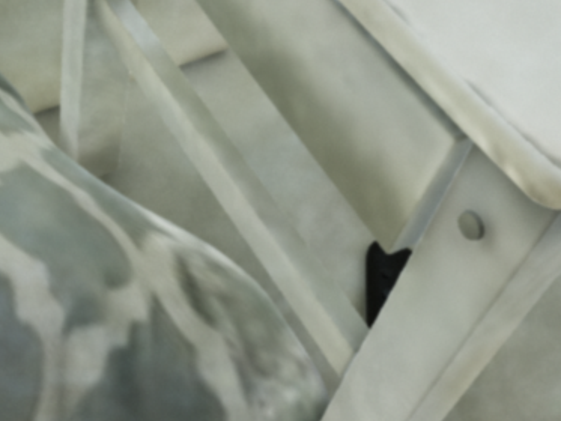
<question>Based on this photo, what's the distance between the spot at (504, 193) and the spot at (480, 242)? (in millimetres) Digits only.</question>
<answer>19</answer>
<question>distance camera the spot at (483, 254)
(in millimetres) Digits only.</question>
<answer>235</answer>
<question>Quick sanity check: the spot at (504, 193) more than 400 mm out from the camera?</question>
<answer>no</answer>
